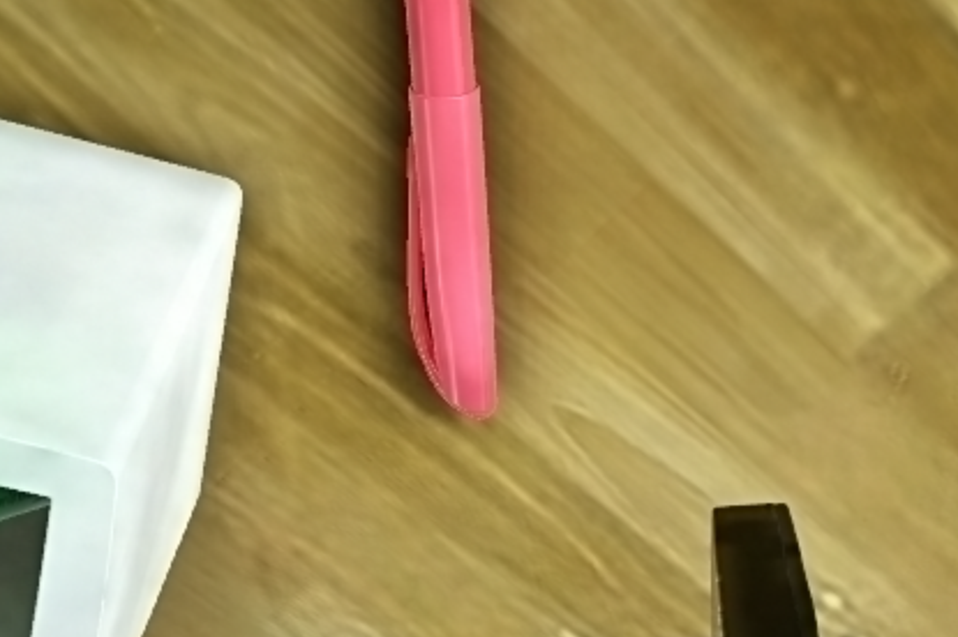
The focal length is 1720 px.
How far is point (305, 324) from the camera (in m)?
0.313
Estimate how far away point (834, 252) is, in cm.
30.8
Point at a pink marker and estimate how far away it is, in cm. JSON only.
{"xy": [432, 61], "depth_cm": 27.6}
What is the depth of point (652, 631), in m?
0.352
